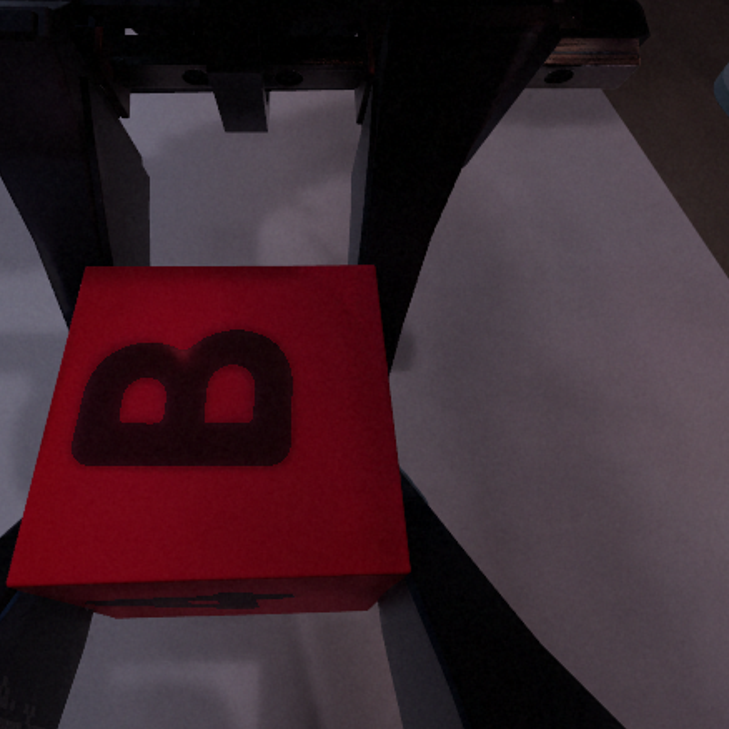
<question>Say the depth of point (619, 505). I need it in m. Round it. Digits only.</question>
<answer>0.23</answer>
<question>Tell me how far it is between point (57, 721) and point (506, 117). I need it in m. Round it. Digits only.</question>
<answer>0.35</answer>
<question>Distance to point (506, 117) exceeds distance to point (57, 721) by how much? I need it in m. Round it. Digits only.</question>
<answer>0.25</answer>
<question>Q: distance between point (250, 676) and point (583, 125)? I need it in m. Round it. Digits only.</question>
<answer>0.33</answer>
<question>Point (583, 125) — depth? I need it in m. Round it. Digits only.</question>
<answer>0.34</answer>
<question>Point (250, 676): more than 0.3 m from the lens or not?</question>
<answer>no</answer>
